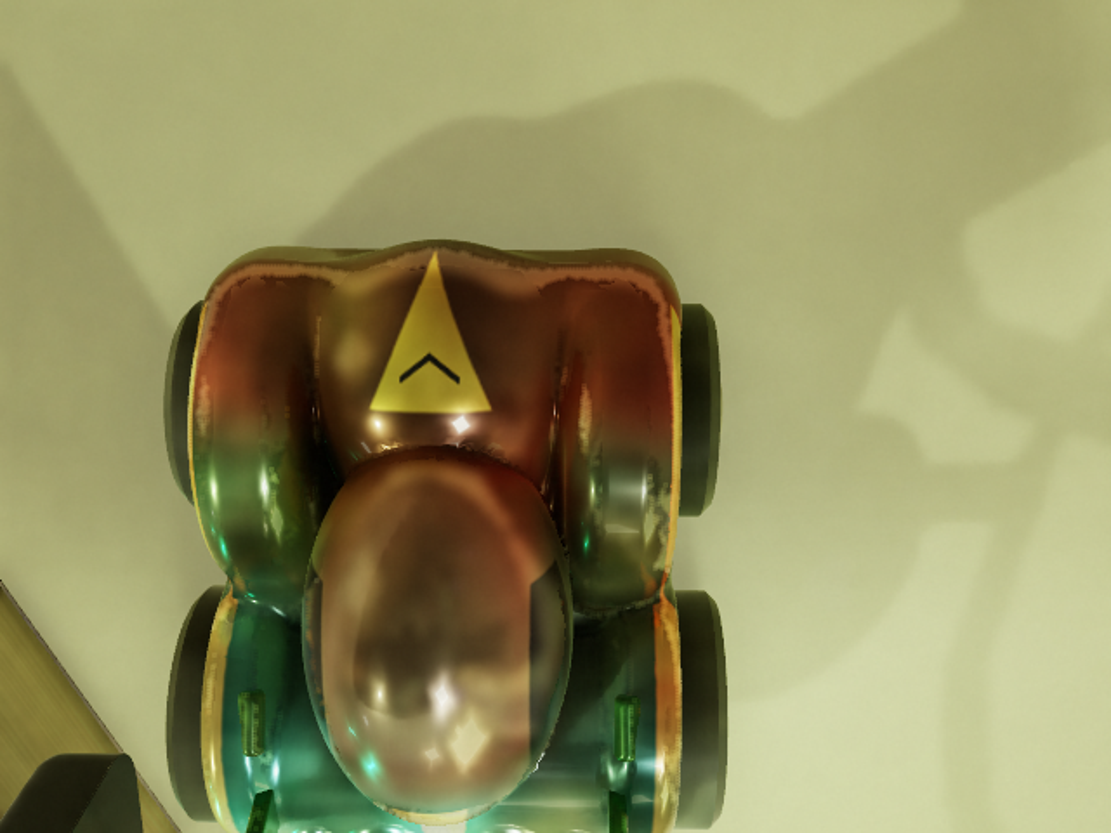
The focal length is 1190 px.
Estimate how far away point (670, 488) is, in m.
0.121
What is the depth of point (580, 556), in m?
0.126
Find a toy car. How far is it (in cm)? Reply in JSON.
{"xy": [469, 663], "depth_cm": 11.2}
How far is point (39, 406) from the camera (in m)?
0.154
